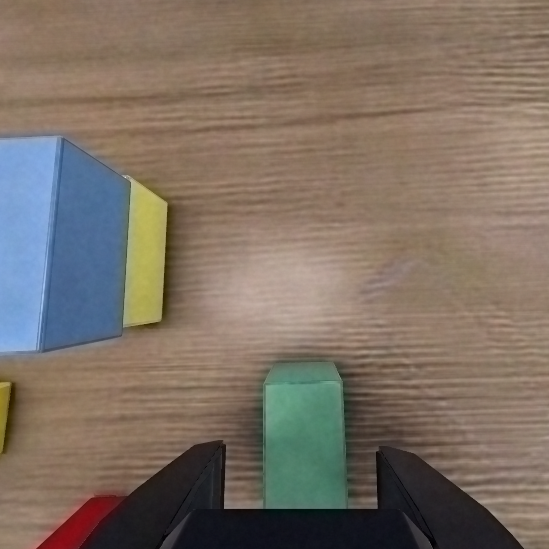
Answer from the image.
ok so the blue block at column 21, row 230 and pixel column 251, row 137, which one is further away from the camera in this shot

Pixel column 251, row 137 is the farther one.

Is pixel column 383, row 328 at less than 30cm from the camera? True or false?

true

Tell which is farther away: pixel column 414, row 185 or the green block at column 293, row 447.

Looks like pixel column 414, row 185.

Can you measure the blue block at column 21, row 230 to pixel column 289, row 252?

8.9cm

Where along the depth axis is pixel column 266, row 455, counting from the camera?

8.8cm, roughly.

